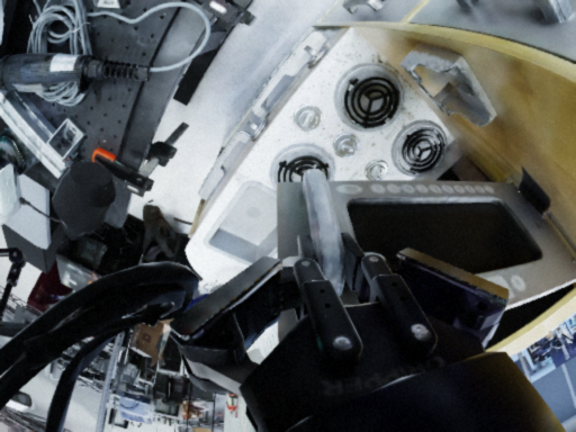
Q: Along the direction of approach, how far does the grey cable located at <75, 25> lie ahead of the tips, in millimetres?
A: 96 millimeters forward.
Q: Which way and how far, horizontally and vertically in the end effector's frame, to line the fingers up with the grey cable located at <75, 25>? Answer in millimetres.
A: Move the gripper 266 millimeters left and 227 millimeters up.
